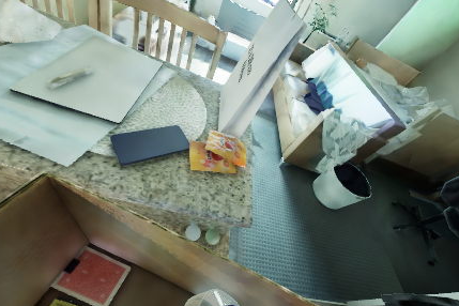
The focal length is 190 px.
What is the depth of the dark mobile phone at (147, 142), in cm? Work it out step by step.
Physical size ~ 14.8 cm
Edge pixels: (114, 151), (184, 134)
Size in the image = sqrt((184 - 114)**2 + (151 - 134)**2) = 72 px
Depth = focal length * physical size / size in the image = 190 * 14.8 / 72 = 39.1 cm
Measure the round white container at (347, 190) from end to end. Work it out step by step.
Physical size ~ 48.8 cm
Edge pixels: (323, 204), (360, 172)
Size in the image = sqrt((360 - 323)**2 + (204 - 172)**2) = 49 px
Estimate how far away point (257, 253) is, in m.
1.352
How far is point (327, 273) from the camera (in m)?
1.456
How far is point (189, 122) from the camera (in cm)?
50.0
